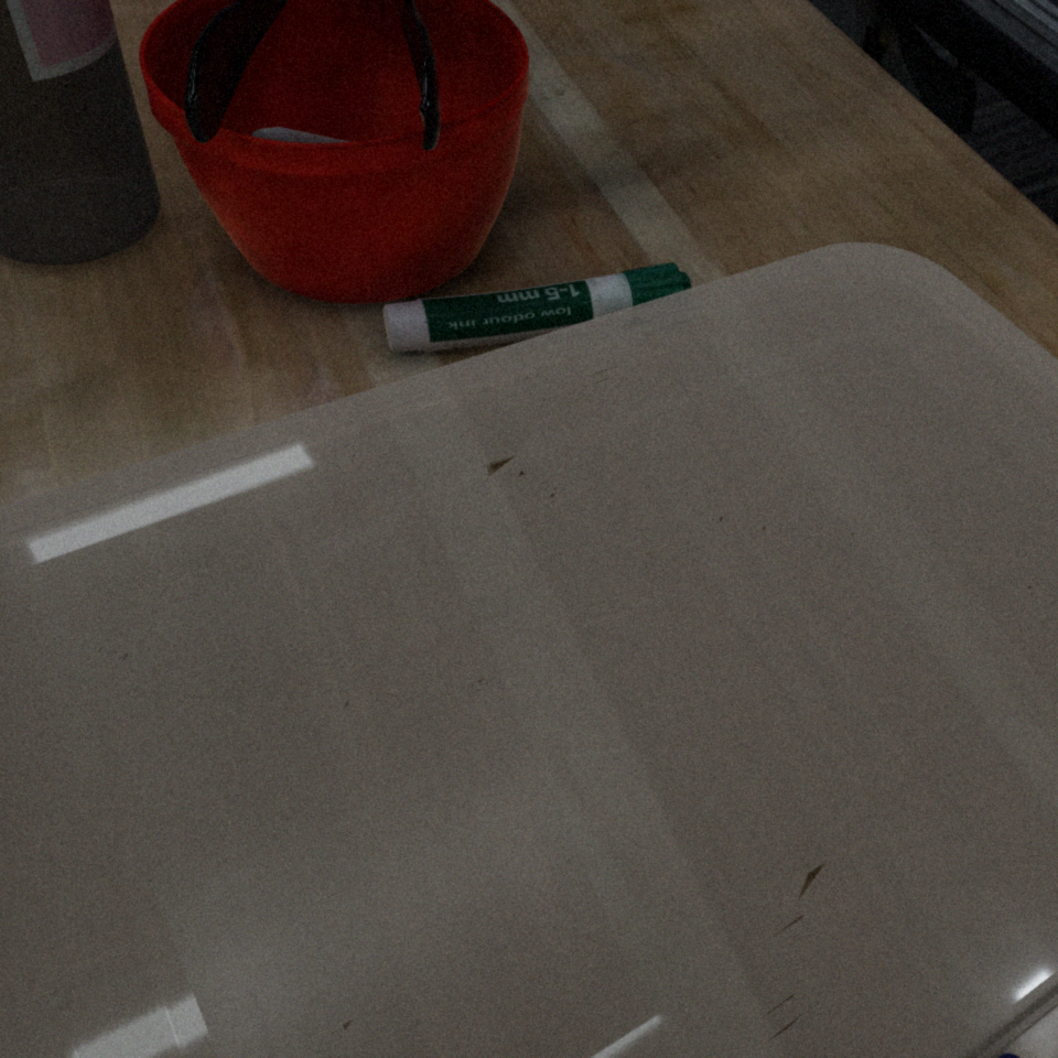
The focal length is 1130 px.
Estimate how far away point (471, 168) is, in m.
0.41
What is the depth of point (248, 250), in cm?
42.9
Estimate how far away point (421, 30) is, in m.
0.37
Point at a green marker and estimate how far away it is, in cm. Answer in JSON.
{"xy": [486, 326], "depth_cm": 42.8}
